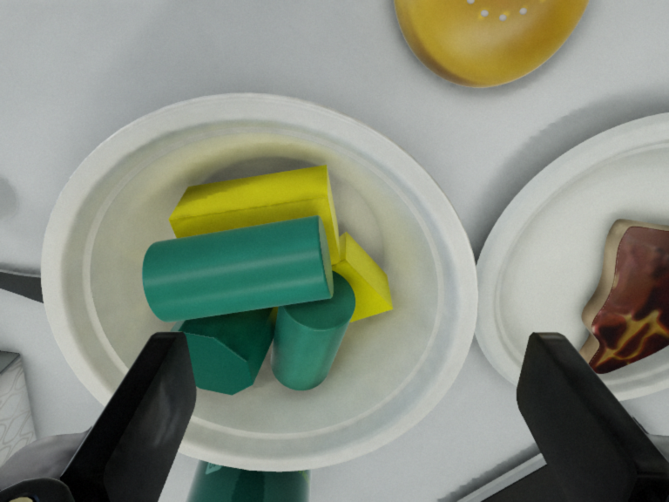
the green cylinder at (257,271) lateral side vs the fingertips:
left
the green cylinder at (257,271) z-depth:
5 inches
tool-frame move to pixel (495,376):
3 inches right, 4 inches down and 4 inches forward
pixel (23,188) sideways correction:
6 inches left
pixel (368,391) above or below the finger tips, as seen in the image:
below
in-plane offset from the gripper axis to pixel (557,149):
4 inches right and 1 inch up
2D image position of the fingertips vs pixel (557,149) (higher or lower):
lower
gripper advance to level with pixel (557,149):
4 inches
